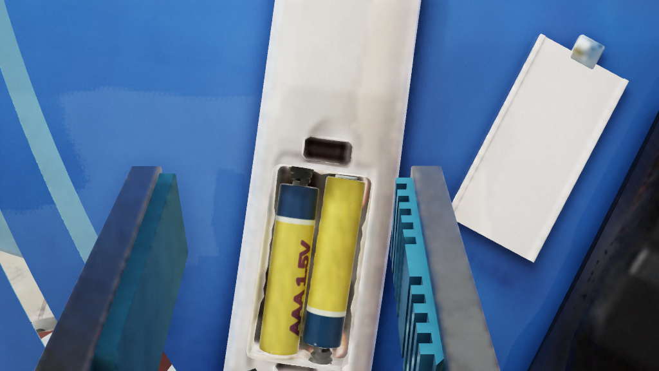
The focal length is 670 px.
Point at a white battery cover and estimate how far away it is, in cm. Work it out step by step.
Position in the image: (560, 123)
Edges: (489, 238), (593, 40)
Size in the image = sqrt((593 - 489)**2 + (238 - 40)**2) = 224 px
Actual size ~ 6.0 cm
Depth = focal length * actual size / size in the image = 670 * 6.0 / 224 = 17.9 cm
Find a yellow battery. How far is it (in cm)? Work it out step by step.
Position in the image: (293, 214)
Edges: (277, 355), (299, 184)
Size in the image = sqrt((299 - 277)**2 + (355 - 184)**2) = 172 px
Actual size ~ 4.4 cm
Depth = focal length * actual size / size in the image = 670 * 4.4 / 172 = 17.1 cm
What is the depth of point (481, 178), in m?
0.181
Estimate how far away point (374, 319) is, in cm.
17.0
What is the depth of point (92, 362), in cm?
9.4
